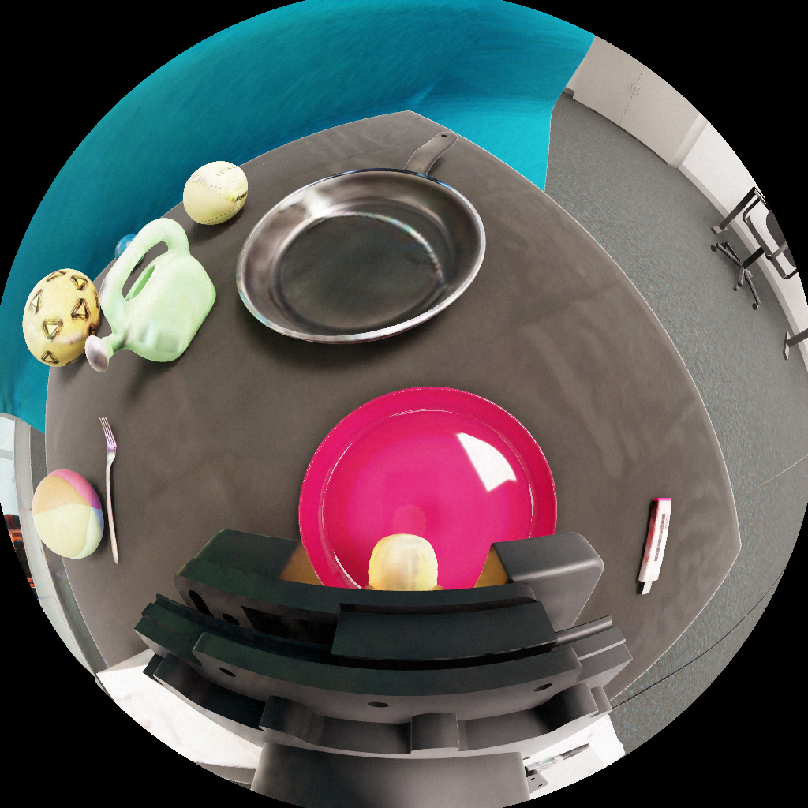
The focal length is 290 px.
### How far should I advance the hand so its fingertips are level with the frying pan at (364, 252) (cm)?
18.0 centimetres

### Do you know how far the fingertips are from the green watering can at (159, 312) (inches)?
11.7 inches

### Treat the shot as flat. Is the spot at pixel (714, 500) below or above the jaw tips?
Above

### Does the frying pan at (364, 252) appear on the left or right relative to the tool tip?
Left

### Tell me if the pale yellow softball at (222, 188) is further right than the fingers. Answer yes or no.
No

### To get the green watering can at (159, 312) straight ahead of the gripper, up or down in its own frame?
Up

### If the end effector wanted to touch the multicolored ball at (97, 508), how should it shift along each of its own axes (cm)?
36.4 centimetres to the left, 3.4 centimetres down and 3.6 centimetres forward

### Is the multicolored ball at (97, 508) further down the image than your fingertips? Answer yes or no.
No

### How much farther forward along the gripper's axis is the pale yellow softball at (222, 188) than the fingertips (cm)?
17.6 centimetres

